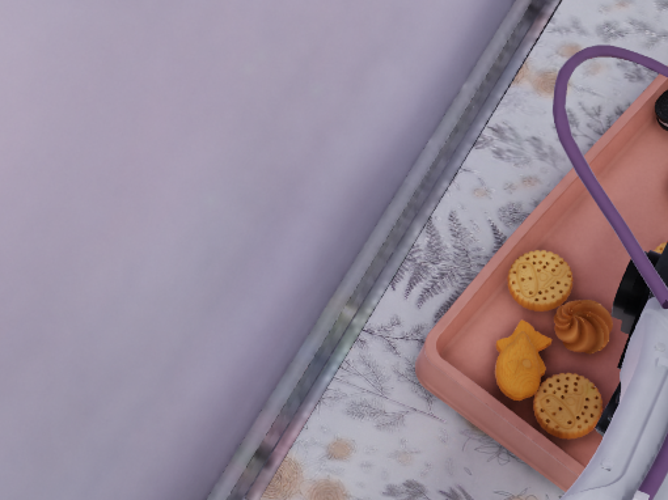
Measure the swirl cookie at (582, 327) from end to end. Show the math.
Physical span ~ 4.4 cm
Edges: (554, 327), (612, 327)
Apparent span = 612 - 554 = 58 px
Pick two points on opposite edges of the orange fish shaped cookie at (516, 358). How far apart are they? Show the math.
Physical span ~ 3.4 cm
Edges: (499, 355), (544, 365)
Apparent span = sqrt((544 - 499)**2 + (365 - 355)**2) = 46 px
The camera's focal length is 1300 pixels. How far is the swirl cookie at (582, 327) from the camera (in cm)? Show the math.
Distance from the camera = focal length * physical span / apparent span = 1300 * 4.4 / 58 = 98.6 cm
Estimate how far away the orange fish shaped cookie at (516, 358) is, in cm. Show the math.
Distance from the camera = focal length * physical span / apparent span = 1300 * 3.4 / 46 = 96.1 cm
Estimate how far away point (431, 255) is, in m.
1.04
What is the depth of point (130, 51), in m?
0.65
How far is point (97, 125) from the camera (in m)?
0.65
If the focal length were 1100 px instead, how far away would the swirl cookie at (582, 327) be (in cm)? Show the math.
Distance from the camera = focal length * physical span / apparent span = 1100 * 4.4 / 58 = 83.4 cm
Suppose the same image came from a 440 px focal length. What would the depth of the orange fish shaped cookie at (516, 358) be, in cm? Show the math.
Distance from the camera = focal length * physical span / apparent span = 440 * 3.4 / 46 = 32.5 cm
